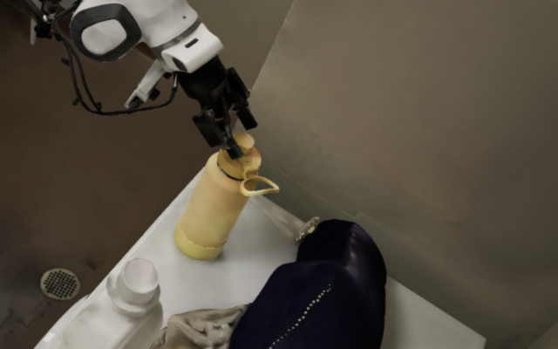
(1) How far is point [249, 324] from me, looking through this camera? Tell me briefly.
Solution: 4.2ft or so.
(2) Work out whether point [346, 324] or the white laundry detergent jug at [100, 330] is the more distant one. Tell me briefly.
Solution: Farther: point [346, 324]
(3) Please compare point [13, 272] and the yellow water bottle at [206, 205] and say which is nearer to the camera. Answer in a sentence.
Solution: The yellow water bottle at [206, 205] is in front.
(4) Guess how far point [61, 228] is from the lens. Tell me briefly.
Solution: Estimated at 9.1ft.
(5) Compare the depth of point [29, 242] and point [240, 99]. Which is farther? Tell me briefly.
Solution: Looks like point [29, 242].
